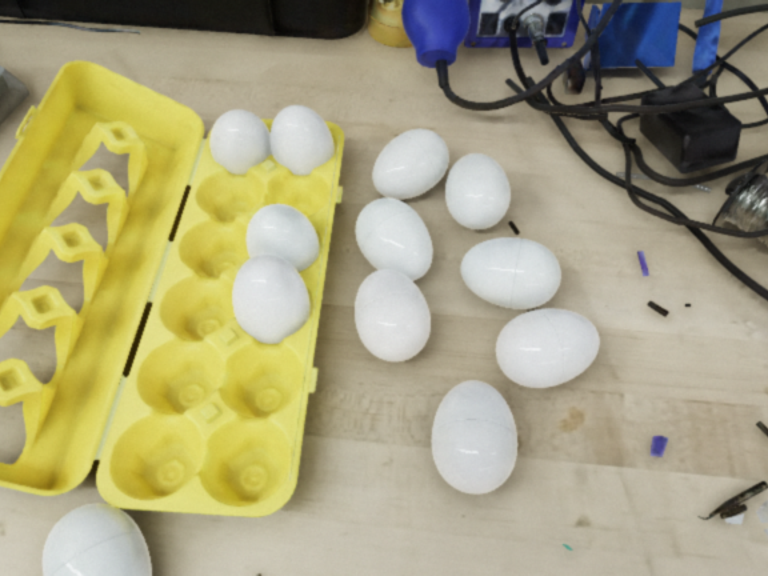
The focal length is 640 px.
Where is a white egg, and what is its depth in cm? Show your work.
Location: (256, 286)
Edges: (244, 262), (292, 334)
Span in pixels = √((292 − 244)² + (334 − 262)²) = 87 px
True span ≈ 5.0 cm
Distance from the camera = focal length × true span / span in pixels = 640 × 5.0 / 87 = 36.8 cm
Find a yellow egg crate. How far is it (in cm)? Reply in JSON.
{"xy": [167, 431], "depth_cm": 35.1}
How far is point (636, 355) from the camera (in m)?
0.396
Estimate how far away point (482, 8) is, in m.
0.555
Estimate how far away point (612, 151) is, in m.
0.507
